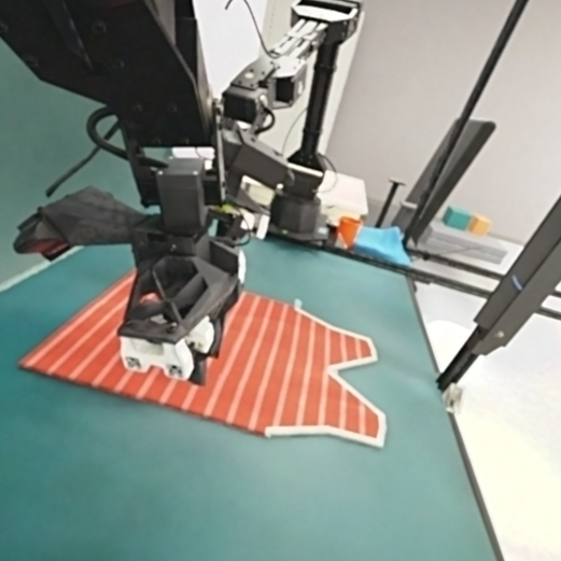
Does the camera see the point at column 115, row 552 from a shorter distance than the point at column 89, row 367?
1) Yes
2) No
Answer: 1
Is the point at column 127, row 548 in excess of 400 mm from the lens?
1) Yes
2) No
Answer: 2
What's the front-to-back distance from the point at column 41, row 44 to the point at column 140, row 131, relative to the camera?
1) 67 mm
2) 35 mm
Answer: 1
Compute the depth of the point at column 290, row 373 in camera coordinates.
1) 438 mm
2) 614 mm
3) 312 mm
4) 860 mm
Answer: 1
